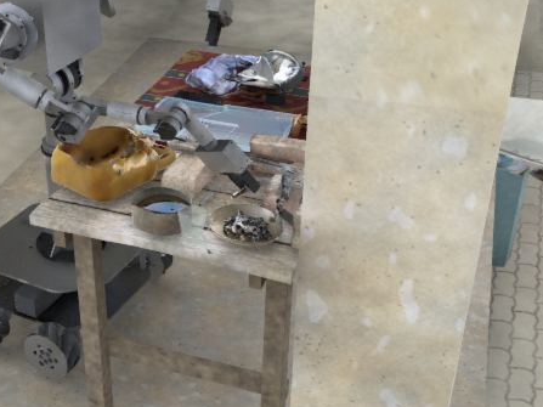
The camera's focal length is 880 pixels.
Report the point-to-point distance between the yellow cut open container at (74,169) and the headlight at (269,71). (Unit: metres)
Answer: About 0.92 metres
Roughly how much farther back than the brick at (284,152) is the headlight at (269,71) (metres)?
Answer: About 0.50 metres
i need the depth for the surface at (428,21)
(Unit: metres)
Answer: About 1.54 metres
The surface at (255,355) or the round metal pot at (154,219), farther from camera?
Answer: The surface at (255,355)
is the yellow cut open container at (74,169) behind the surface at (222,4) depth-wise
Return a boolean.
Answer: False
